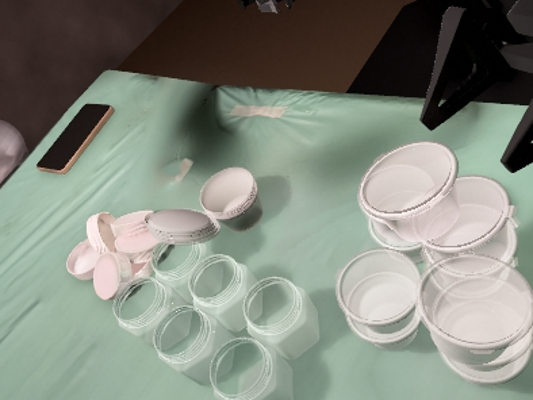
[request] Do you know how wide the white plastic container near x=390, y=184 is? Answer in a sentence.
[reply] Edge to edge, the white plastic container near x=390, y=184 spans 68 mm.
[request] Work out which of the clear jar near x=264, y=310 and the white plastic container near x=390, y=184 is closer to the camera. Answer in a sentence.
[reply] Out of the clear jar near x=264, y=310 and the white plastic container near x=390, y=184, closest to the camera is the white plastic container.
